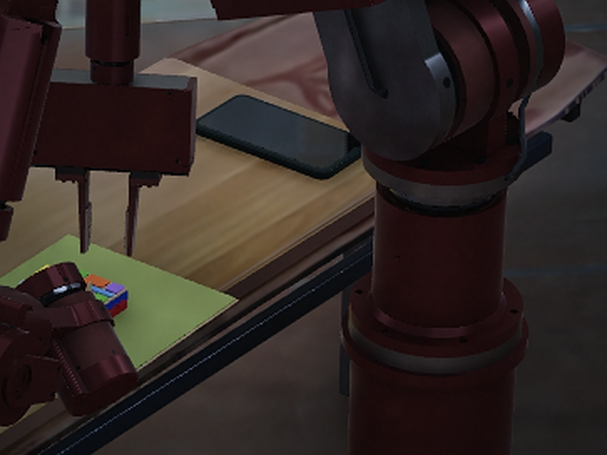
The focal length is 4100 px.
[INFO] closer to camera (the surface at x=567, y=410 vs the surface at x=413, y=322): surface at x=413, y=322
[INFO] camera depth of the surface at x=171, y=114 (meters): 3.5
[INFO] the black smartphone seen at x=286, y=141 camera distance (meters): 3.9
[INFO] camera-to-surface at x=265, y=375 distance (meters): 4.5
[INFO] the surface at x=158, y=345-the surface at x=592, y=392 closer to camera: surface at x=158, y=345
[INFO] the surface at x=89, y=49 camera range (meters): 3.4
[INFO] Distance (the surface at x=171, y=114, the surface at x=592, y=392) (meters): 1.1
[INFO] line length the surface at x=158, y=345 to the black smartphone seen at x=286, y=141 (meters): 0.4
